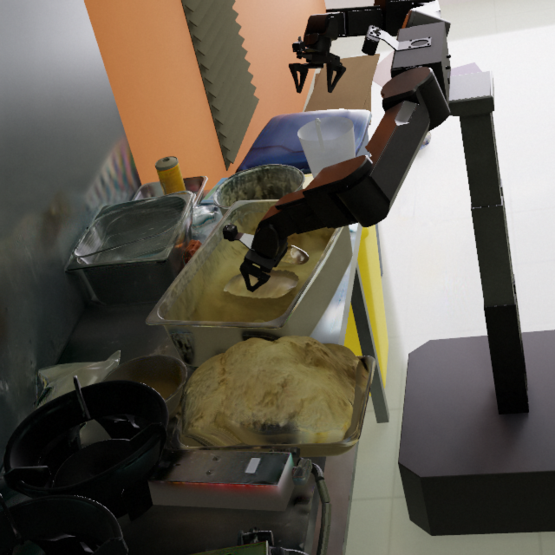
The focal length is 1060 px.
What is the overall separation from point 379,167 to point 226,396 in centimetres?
51.2

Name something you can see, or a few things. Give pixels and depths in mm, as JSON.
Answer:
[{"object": "rectangular grey container", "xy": [160, 221], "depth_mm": 2622}]

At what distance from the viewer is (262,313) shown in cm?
235.0

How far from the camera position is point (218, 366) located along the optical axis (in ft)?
6.53

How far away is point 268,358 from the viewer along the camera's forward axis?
1.96 m

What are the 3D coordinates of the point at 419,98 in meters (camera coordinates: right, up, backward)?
(0.294, 0.371, -2.186)

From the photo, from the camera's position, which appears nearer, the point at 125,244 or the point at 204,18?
the point at 125,244

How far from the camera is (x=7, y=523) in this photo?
1793 millimetres

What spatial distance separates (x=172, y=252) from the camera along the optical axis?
99.18 inches

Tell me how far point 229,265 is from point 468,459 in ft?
2.69

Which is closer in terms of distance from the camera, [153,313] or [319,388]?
[319,388]

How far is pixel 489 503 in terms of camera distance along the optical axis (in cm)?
271.2

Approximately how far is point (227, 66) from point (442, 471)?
2.07m

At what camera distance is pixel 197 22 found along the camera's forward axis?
380.2 centimetres

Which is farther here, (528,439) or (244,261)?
(528,439)

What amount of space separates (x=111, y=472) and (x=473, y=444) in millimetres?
1252

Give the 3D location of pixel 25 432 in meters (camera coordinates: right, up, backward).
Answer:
(-0.475, -0.292, -1.990)

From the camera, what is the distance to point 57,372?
7.460 feet
